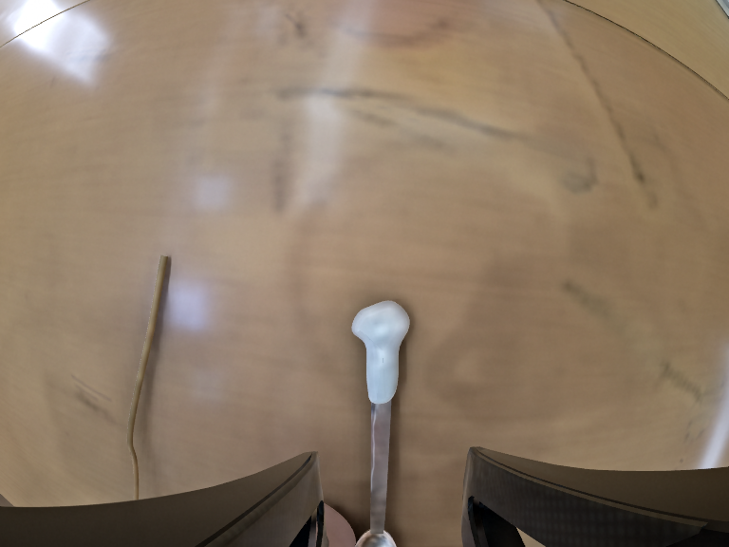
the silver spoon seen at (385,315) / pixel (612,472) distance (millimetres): 92
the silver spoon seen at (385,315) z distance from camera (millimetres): 118
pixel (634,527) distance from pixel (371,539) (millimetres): 156
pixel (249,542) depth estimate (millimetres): 23
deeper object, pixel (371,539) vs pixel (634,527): pixel (371,539)
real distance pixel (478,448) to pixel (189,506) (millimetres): 60
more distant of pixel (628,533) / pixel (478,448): pixel (478,448)
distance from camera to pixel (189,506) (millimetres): 25
